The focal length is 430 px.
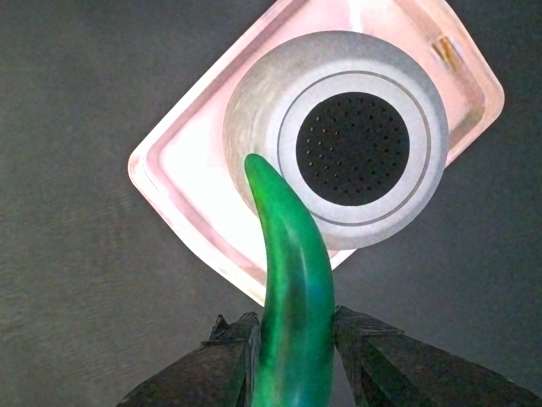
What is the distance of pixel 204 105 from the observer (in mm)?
283

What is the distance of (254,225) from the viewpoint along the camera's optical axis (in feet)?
0.987

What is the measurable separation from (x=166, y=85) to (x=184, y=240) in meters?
0.103

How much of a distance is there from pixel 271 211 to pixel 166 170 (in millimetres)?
172

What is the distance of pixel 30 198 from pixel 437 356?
11.12 inches

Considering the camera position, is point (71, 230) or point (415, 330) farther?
point (415, 330)

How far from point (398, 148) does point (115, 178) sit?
0.193 m

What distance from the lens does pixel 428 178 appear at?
0.602 ft

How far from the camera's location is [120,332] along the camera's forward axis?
314mm

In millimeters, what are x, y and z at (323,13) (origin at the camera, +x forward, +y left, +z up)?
(275, -34, 121)

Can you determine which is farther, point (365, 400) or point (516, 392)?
point (365, 400)

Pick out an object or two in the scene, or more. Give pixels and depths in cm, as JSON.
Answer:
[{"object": "gray tapered container", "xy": [377, 208], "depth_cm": 18.7}]

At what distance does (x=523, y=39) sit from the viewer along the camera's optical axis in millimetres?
285

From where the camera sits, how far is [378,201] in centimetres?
18.7

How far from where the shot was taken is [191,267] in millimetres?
307

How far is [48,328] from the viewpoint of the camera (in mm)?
312

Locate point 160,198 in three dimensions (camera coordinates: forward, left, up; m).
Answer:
(0.284, 0.073, 0.003)

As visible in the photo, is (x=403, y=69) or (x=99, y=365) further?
(x=99, y=365)
